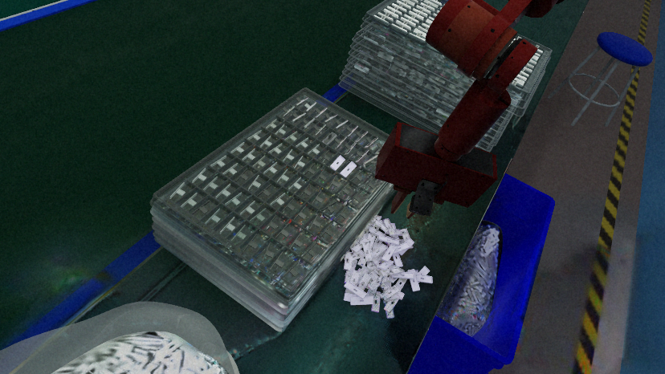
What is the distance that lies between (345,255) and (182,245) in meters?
0.254

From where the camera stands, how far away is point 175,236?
659mm

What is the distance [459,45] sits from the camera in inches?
18.07

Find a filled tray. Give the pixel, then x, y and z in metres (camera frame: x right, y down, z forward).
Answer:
[384, 99], at (0.120, -0.201, 1.044)

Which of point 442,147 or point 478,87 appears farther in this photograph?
point 442,147

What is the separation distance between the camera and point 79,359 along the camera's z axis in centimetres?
56.3

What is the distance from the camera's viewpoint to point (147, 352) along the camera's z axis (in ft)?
1.906

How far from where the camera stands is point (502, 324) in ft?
4.371

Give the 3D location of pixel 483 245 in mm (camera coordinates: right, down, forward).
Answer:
(489, 189, 1467)

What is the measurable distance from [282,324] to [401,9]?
2.440 feet

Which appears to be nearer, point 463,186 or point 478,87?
point 478,87

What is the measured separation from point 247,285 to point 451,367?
0.898 meters

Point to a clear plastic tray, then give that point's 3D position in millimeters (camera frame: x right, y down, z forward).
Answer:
(275, 282), at (-72, 123, 586)

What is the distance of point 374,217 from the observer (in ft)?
2.648

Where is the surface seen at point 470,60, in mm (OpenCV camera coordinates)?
(140, -127, 457)

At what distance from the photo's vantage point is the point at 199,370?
581 millimetres

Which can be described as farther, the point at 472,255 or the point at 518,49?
the point at 472,255

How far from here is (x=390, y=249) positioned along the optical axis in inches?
30.36

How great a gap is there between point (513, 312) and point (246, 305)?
923 mm
